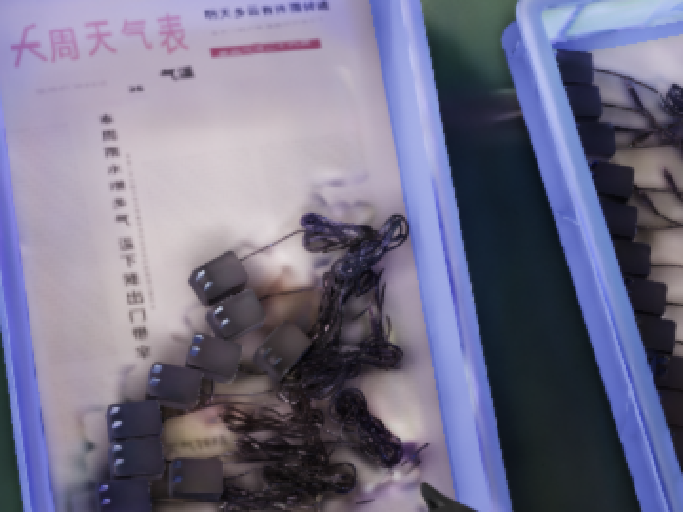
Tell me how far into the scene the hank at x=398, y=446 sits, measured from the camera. 8.9ft
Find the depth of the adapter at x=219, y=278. 9.0ft
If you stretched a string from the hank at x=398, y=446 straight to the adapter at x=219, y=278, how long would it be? 0.7ft
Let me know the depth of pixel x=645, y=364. 8.9ft
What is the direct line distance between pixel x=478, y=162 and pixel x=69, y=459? 1.7ft
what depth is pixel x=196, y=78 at 9.3ft
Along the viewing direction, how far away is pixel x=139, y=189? 9.1ft
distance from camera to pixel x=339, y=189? 9.2ft
